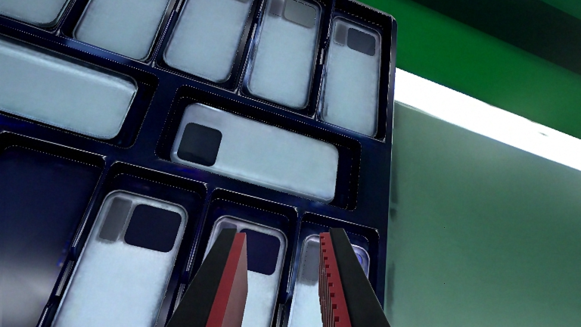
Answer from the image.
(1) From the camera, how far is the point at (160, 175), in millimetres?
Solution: 251 mm
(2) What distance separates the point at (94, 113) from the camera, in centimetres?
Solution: 26 cm
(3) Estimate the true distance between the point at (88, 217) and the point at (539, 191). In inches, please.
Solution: 18 in
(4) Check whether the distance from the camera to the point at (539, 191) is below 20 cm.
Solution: nope
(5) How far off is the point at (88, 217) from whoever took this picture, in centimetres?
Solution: 23 cm
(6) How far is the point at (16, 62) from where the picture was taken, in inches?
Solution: 10 in
